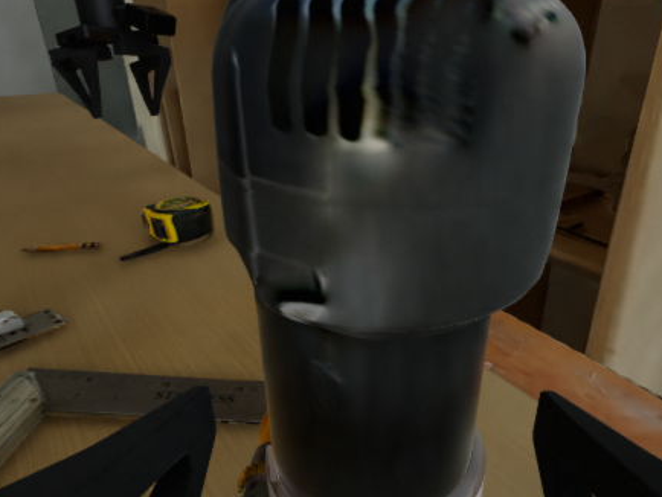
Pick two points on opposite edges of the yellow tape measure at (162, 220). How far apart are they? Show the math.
Physical size: about 5.0 cm
Edges: (159, 202), (168, 246)
Size in pixels = sqrt((168 - 159)^2 + (246 - 202)^2) = 45 px
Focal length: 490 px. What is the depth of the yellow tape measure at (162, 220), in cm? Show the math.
Depth = focal length * physical size / size in pixels = 490 * 5.0 / 45 = 54.4 cm
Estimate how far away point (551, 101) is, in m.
0.084
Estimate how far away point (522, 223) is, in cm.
9.2
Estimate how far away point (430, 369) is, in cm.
11.0
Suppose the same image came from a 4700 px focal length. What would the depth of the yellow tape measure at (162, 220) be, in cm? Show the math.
Depth = focal length * physical size / size in pixels = 4700 * 5.0 / 45 = 522.2 cm
